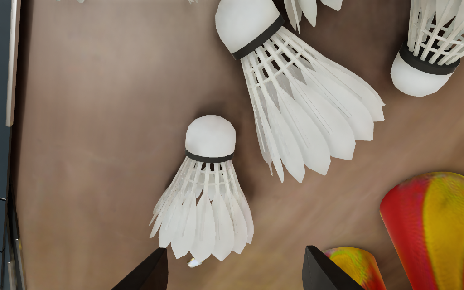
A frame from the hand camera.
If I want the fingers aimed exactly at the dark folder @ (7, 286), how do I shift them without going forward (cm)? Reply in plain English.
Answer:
Move 21.2 cm left and 15.5 cm down.
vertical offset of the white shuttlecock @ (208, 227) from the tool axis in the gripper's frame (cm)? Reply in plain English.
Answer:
The TCP, moving up or down in gripper coordinates to center on the white shuttlecock @ (208, 227), needs to go 3.0 cm down.
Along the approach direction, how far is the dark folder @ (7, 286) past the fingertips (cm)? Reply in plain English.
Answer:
Roughly 12.5 cm.
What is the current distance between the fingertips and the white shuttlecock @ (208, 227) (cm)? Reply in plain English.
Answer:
That's about 6.6 cm.
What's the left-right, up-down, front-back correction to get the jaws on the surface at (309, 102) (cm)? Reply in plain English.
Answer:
You'd move 3.0 cm right, 4.7 cm up and 4.0 cm forward.
